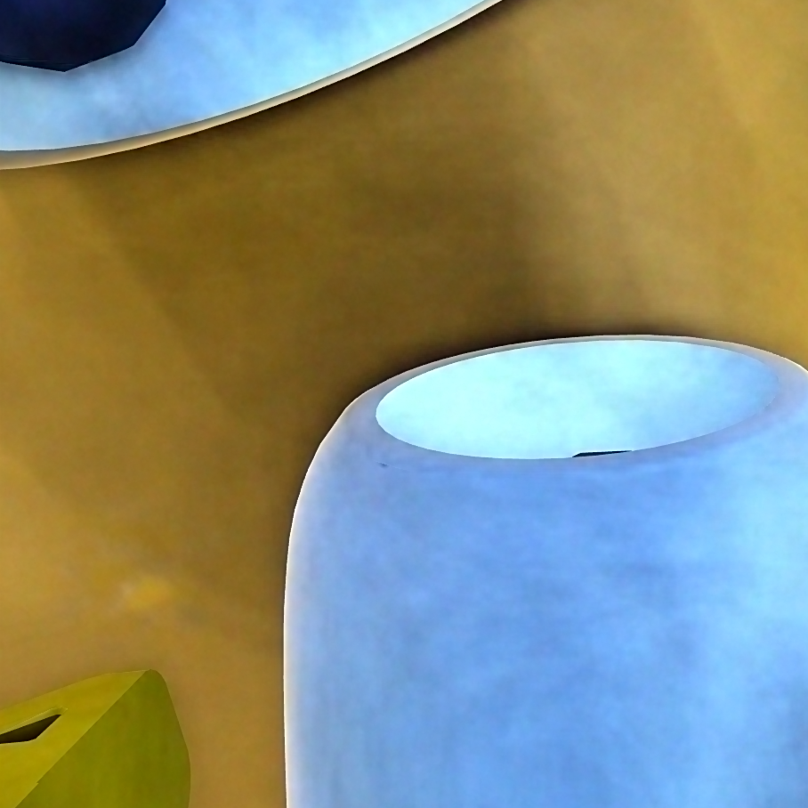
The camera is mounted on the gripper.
Is the tool tip left of pixel (196, 157)?
No.
In the image seen by the wrist camera, must the arm shift upward or downward to aim at pixel (196, 157)?
Up.
how far till the fingertips are even with pixel (196, 157)
Answer in cm. Round it.
4cm.
